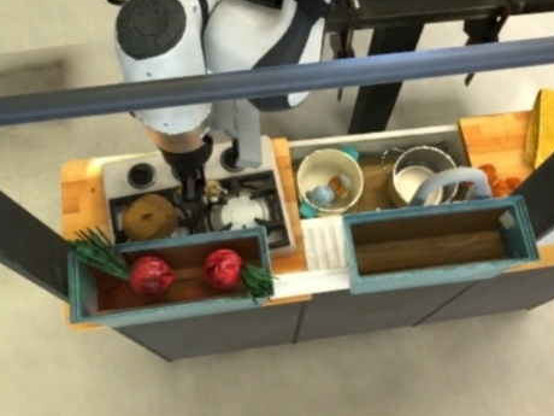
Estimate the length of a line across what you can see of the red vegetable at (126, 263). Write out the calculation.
Physical span ≈ 12.7 cm
Endpoints: (80, 238), (167, 286)
Span in pixels = √((167 - 80)² + (286 - 238)²) = 99 px
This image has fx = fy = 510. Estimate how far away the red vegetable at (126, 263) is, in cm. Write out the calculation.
Depth = focal length × physical span / span in pixels = 510 × 12.7 / 99 = 65.4 cm
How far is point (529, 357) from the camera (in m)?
1.428
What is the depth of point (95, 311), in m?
0.709
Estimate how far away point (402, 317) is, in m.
1.258
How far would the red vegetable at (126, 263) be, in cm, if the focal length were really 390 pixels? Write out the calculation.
Depth = focal length × physical span / span in pixels = 390 × 12.7 / 99 = 50.0 cm
